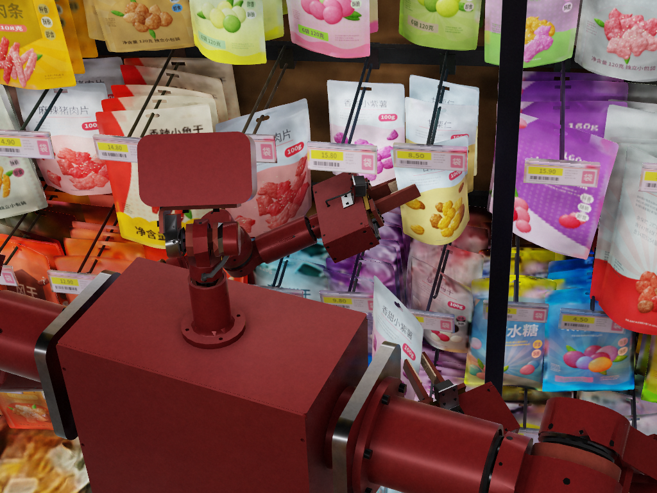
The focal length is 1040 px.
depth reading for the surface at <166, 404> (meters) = 1.06
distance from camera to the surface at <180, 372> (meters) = 1.04
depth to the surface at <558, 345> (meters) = 1.77
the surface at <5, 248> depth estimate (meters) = 1.90
